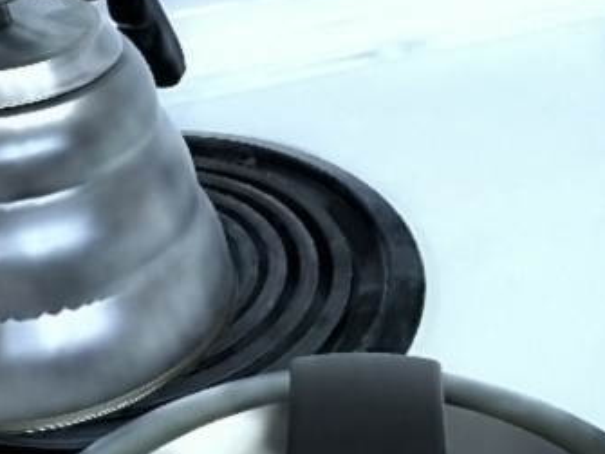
Relative to the camera, the gooseneck kettle at pixel (130, 261) sits at a depth of 0.29 m.
The distance of the spot at (560, 234) from the gooseneck kettle at pixel (130, 261) is about 0.20 m.
Of the spot at (360, 29) and the spot at (114, 53), the one farther from the camera is the spot at (360, 29).
Going straight from the spot at (360, 29) to the spot at (102, 134) covers 0.33 m.
The z-distance from the camera to the spot at (269, 183) is 0.42 m.
Between the spot at (452, 349) and the spot at (293, 313), the distance is 0.06 m.
The z-distance from the camera to the spot at (102, 134) is 0.28 m.
